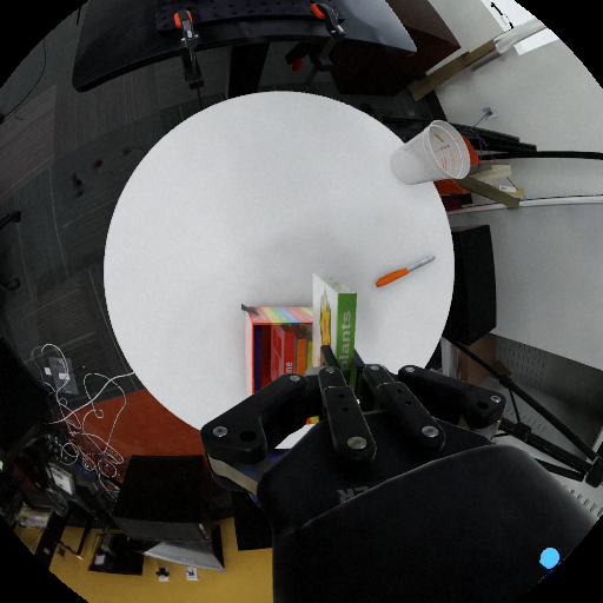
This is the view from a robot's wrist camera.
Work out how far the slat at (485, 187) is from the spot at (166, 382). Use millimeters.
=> 1183 mm or so.
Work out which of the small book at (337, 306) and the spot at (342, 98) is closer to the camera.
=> The small book at (337, 306) is nearer the lens.
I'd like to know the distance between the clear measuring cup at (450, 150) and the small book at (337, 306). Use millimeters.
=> The distance is about 369 mm.
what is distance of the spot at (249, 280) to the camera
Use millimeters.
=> 338 mm or so.
